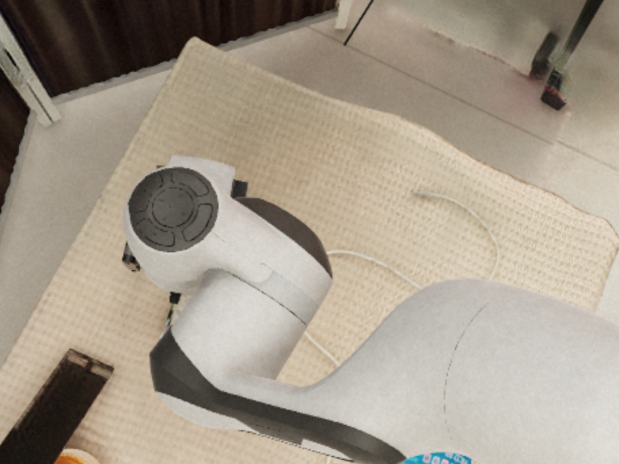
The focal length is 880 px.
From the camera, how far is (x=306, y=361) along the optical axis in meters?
1.06

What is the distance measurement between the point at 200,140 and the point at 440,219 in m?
0.32

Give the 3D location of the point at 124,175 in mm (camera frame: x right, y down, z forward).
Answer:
(-227, -69, 1088)

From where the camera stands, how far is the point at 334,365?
3.475 feet

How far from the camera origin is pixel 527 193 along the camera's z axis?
112.2 centimetres

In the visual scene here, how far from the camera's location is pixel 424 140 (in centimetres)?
112.7

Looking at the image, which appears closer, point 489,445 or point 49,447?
point 489,445

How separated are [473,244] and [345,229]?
6.37 inches

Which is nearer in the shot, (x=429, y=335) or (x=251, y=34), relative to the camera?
(x=429, y=335)

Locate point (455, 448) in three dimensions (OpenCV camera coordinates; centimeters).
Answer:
(8.8, 13.1, 53.3)

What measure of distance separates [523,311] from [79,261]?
686mm

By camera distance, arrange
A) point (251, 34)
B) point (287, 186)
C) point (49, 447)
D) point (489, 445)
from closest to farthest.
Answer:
point (489, 445), point (49, 447), point (287, 186), point (251, 34)

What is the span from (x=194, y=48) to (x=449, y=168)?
36.0 centimetres

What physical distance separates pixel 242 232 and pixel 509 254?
51.5cm

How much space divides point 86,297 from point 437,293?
0.61m

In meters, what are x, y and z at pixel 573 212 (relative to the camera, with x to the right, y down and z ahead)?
(0.337, -0.025, 1.122)

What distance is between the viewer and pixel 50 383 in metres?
0.99

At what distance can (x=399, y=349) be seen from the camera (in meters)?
0.54

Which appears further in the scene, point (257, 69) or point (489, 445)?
point (257, 69)

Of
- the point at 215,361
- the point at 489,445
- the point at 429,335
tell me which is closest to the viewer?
the point at 489,445

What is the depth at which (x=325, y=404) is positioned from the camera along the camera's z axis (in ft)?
1.90

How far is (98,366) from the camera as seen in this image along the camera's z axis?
40.40 inches

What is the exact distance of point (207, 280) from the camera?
720mm
